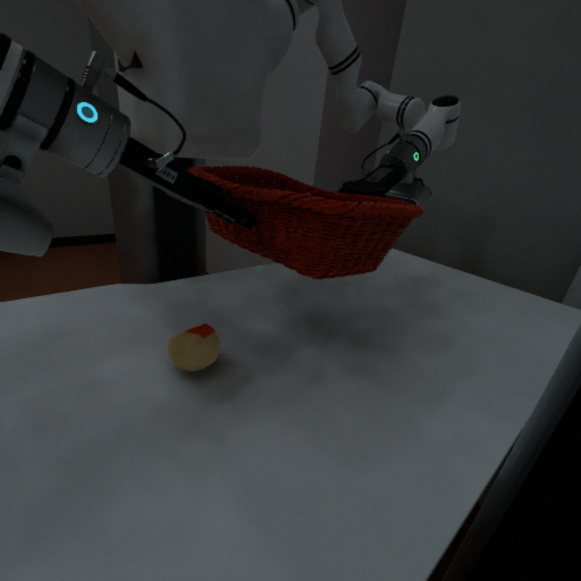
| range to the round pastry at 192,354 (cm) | 35.5 |
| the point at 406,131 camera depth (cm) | 101.7 |
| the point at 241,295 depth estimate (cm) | 58.8 |
